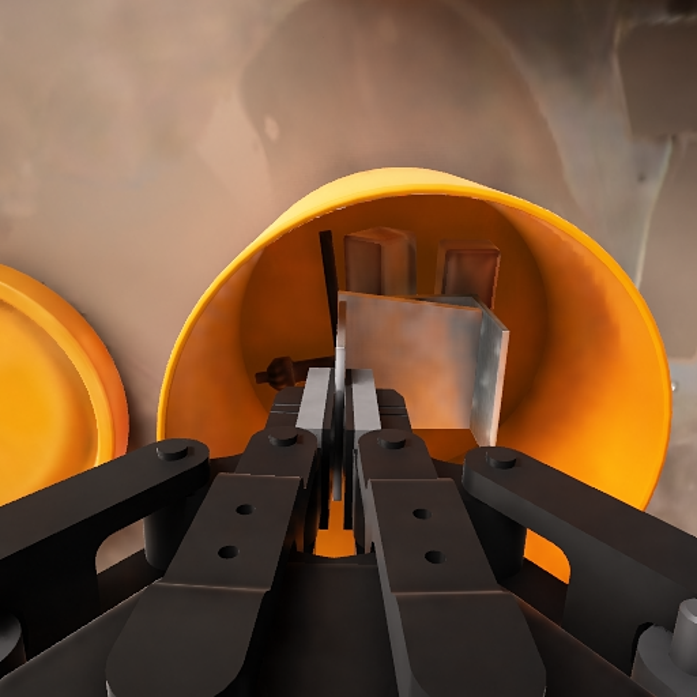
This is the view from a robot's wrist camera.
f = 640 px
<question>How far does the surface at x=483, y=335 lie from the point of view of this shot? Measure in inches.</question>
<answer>approx. 7.1 in</answer>
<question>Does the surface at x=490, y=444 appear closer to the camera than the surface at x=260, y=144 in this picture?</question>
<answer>yes</answer>
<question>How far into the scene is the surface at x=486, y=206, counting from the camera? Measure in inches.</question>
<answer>approx. 8.1 in</answer>
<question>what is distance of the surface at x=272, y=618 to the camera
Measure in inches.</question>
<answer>approx. 2.8 in</answer>
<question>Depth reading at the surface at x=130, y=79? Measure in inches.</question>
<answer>approx. 7.9 in</answer>
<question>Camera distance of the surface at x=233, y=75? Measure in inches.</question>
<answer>approx. 7.9 in</answer>
